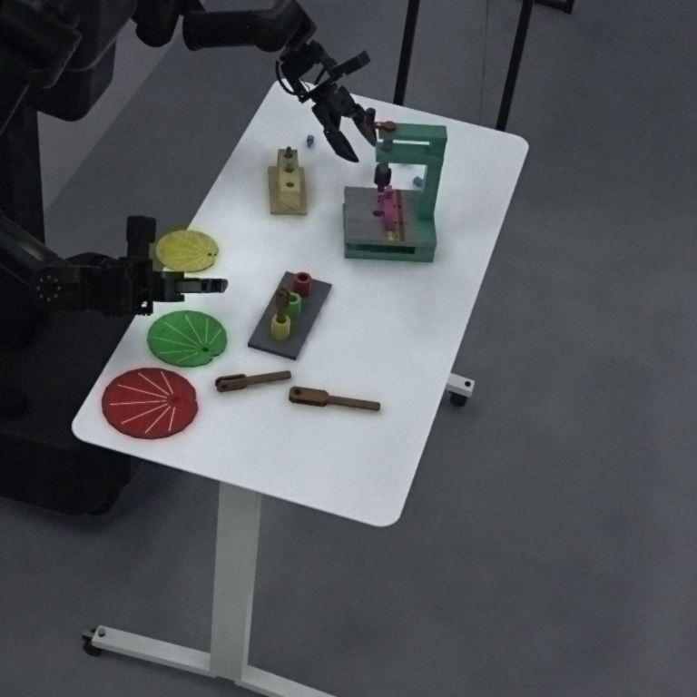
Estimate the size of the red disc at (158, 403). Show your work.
Actual size ≈ 17.0 cm
Endpoints: (101, 403), (197, 403)
Size in pixels = 197 - 101 = 96 px
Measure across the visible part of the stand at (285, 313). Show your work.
Actual size ≈ 9.9 cm
Endpoints: (268, 305), (312, 326)
Size in pixels = √((312 - 268)² + (326 - 305)²) = 49 px
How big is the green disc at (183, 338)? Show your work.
Actual size ≈ 14.8 cm
Endpoints: (147, 338), (226, 338)
Size in pixels = 226 - 147 = 79 px
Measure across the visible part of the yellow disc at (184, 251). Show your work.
Actual size ≈ 12.2 cm
Endpoints: (156, 251), (217, 251)
Size in pixels = 217 - 156 = 61 px
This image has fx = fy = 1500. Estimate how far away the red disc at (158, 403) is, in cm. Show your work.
Distance = focal length · actual size / size in pixels = 1500 · 17.0 / 96 = 265.6 cm
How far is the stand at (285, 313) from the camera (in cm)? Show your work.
Distance = focal length · actual size / size in pixels = 1500 · 9.9 / 49 = 303.1 cm
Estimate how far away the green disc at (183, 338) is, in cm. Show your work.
Distance = focal length · actual size / size in pixels = 1500 · 14.8 / 79 = 281.0 cm
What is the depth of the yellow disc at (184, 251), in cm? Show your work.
Distance = focal length · actual size / size in pixels = 1500 · 12.2 / 61 = 300.0 cm
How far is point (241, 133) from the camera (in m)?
4.582
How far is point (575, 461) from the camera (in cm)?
376.9
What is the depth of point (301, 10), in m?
3.135
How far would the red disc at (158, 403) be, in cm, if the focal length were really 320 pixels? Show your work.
Distance = focal length · actual size / size in pixels = 320 · 17.0 / 96 = 56.7 cm
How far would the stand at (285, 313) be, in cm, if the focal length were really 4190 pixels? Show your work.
Distance = focal length · actual size / size in pixels = 4190 · 9.9 / 49 = 846.6 cm
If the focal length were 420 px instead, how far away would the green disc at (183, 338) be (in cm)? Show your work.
Distance = focal length · actual size / size in pixels = 420 · 14.8 / 79 = 78.7 cm
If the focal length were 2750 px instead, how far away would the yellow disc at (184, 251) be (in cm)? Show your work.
Distance = focal length · actual size / size in pixels = 2750 · 12.2 / 61 = 550.0 cm
